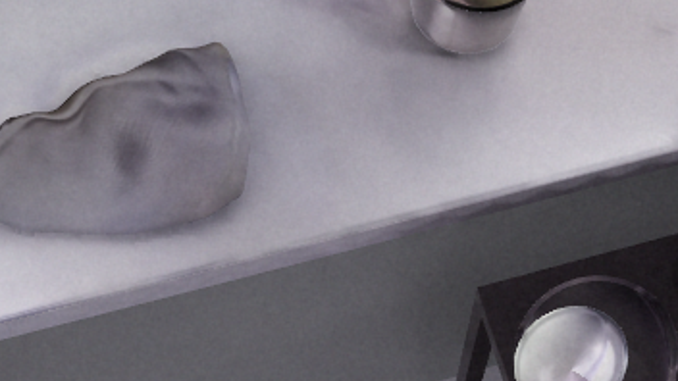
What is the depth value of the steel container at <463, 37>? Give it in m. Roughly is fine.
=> roughly 1.5 m
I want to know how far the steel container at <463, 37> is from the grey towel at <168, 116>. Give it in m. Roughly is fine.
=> roughly 0.3 m
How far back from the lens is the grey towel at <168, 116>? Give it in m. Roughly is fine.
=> roughly 1.4 m
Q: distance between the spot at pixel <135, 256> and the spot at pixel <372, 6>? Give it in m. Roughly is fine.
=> roughly 0.4 m
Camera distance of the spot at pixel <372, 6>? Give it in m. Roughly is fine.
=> roughly 1.5 m
